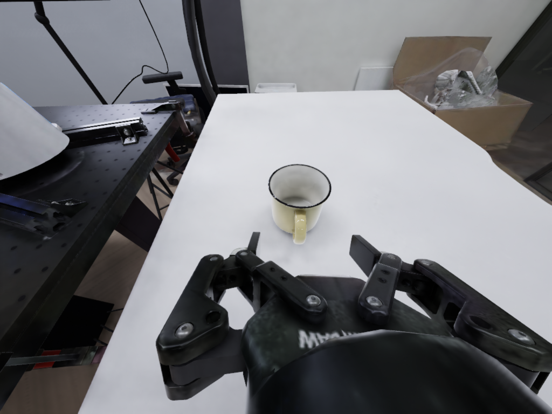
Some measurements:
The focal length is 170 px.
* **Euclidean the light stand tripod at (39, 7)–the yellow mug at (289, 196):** 100 cm
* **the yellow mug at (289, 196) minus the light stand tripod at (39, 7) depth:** -19 cm
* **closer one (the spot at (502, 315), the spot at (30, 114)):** the spot at (502, 315)
